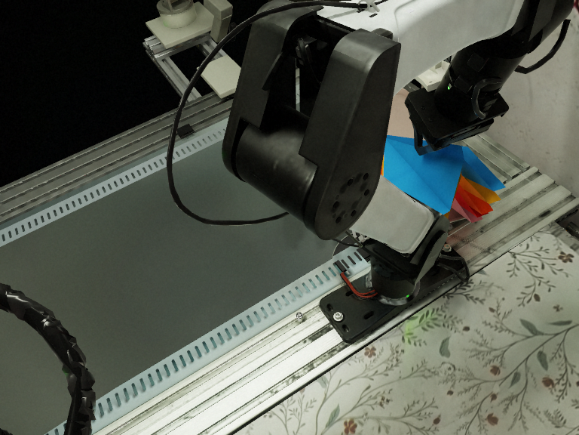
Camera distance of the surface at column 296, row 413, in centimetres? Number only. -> 53.0
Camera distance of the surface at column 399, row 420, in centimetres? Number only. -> 51.3
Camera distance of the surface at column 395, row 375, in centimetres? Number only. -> 54.4
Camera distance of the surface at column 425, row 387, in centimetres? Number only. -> 53.1
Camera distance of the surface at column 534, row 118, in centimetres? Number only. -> 67.5
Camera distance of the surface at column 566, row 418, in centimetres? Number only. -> 49.5
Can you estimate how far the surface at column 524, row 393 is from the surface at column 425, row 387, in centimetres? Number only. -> 10.9
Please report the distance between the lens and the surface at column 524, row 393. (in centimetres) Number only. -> 51.5
